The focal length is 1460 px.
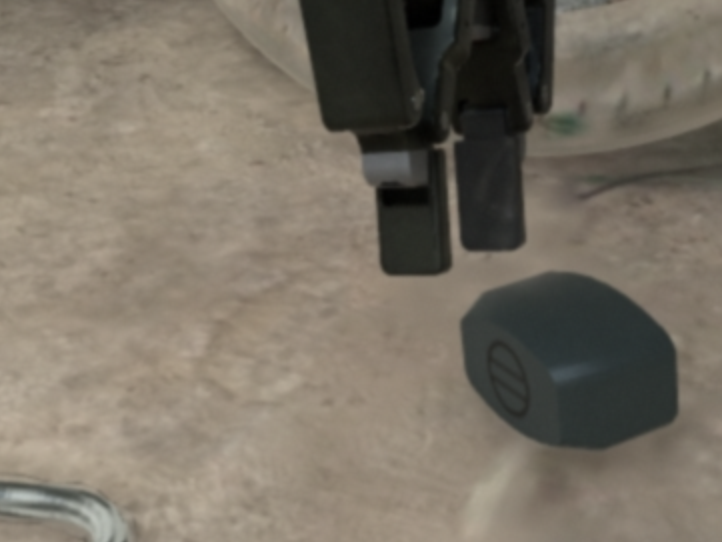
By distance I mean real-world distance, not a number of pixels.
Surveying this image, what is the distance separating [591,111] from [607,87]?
1.4 centimetres

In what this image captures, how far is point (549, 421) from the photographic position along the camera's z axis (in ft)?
1.772

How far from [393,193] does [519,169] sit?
0.061 m

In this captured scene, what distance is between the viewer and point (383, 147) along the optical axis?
1.391 ft

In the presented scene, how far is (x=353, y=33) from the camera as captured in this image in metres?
0.403

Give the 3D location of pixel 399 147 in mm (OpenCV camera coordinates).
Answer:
(11, -36, 422)

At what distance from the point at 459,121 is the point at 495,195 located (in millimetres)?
28

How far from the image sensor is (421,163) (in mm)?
427

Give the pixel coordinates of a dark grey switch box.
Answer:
(613, 367)

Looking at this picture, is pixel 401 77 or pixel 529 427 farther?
pixel 529 427

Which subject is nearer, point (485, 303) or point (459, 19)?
point (459, 19)

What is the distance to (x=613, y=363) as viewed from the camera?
0.527 meters

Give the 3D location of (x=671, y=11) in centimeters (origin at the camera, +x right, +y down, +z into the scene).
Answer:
(15.1, -12.6, 71.5)

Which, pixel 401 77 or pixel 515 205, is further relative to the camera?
pixel 515 205

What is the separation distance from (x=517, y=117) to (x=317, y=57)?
0.097 meters

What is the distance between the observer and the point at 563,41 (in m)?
0.724

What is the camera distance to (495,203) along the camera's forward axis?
490mm

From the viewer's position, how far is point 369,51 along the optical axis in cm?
40.3
